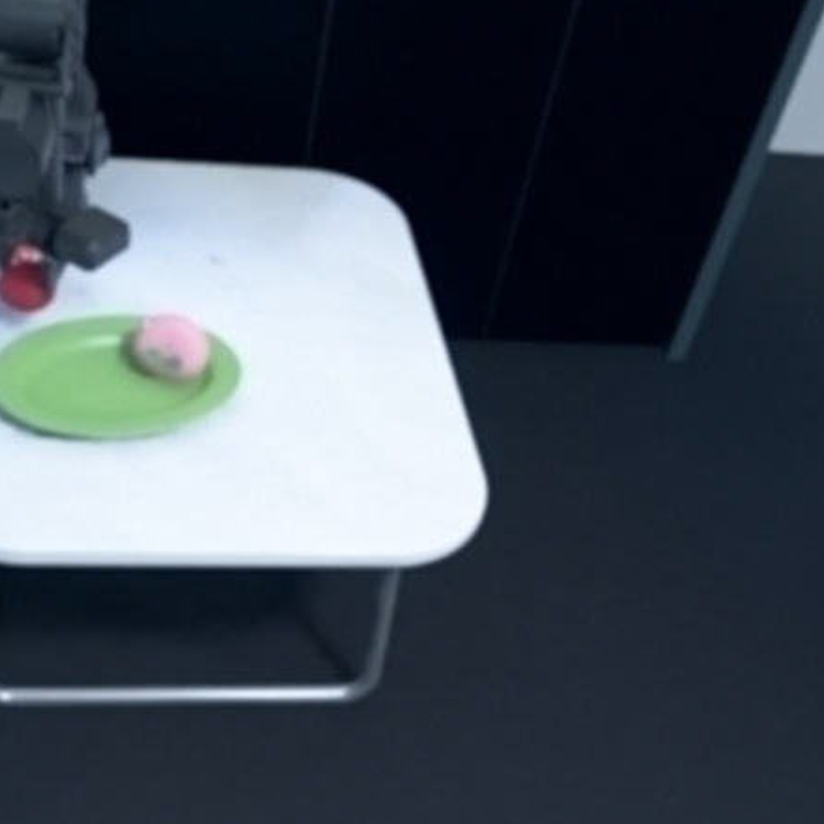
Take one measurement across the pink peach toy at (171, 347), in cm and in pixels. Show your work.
Real size ≈ 6.5 cm
Edges: (145, 321), (197, 373)
Size in pixels = √((197 − 145)² + (373 − 321)²) = 74 px
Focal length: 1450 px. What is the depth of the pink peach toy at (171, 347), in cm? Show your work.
Depth = focal length × real size / size in pixels = 1450 × 6.5 / 74 = 127.4 cm
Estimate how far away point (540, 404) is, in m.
1.927
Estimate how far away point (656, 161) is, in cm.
180.1
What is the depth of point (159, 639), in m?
1.550
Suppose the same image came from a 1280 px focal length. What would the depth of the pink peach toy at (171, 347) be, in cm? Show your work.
Depth = focal length × real size / size in pixels = 1280 × 6.5 / 74 = 112.4 cm
